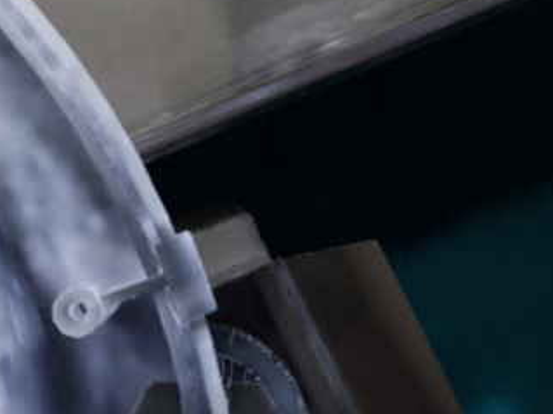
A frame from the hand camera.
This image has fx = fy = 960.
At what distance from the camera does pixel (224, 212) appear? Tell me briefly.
Roughly 0.545 m.
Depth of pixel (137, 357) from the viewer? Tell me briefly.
I'd say 0.117 m.
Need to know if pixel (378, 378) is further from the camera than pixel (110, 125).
yes
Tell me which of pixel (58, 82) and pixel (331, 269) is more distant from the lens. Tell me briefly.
I'd go with pixel (331, 269).
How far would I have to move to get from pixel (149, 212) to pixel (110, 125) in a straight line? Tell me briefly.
Roughly 0.009 m.
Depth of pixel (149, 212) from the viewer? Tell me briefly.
Maybe 0.088 m.
